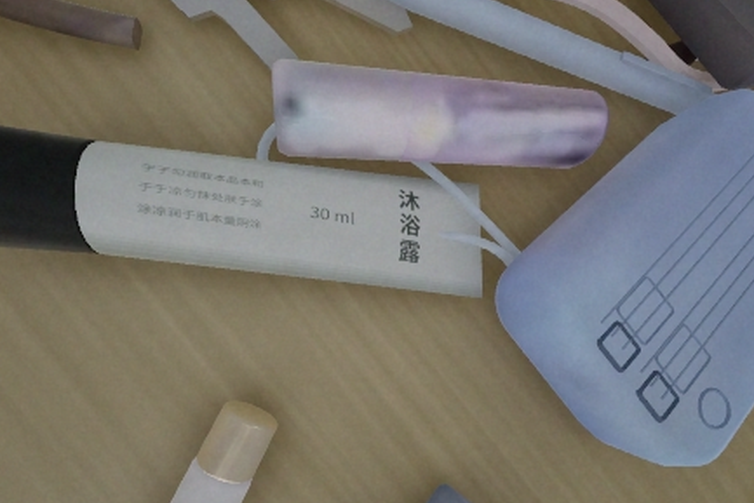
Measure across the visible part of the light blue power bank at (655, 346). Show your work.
Real span ≈ 8.1 cm
Opposite edges: (614, 165), (682, 466)
Apparent span = √((682 - 614)² + (466 - 165)²) = 309 px
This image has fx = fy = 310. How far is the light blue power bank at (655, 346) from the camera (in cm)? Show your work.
Depth = focal length × real span / apparent span = 310 × 8.1 / 309 = 8.1 cm
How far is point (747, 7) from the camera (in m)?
0.10
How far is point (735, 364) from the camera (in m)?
0.08
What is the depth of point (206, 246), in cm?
6.8
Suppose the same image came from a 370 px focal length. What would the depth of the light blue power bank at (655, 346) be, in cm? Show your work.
Depth = focal length × real span / apparent span = 370 × 8.1 / 309 = 9.7 cm
